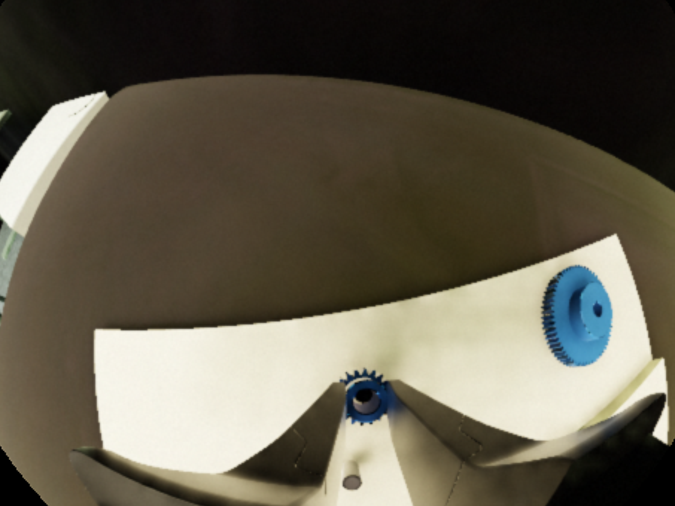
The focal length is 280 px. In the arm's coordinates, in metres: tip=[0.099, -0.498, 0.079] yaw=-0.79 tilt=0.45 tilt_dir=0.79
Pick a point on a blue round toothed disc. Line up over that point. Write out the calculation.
Blue round toothed disc: pixel (584, 314)
Spot straight below the gripper: (358, 390)
Offset right in the picture: about 0.124 m
Offset up in the picture: about 0.018 m
Picture right, in the arm's axes = (cos(yaw), sin(yaw)) = (cos(-0.79), sin(-0.79)) = (0.704, -0.710)
Picture up, in the arm's axes = (-sin(yaw), cos(yaw)) = (0.710, 0.704)
Move = offset right * picture right + offset up * picture up = 0.124 * (0.704, -0.710) + 0.018 * (0.710, 0.704) = (0.100, -0.075) m
Goal = tip + move = (0.099, -0.498) + (0.100, -0.075) = (0.199, -0.573) m
Length of the move = sqrt(0.100^2 + (-0.075)^2) = 0.125 m
Lined up before moving (within 0.02 m)? 0.125 >= 0.02, so no
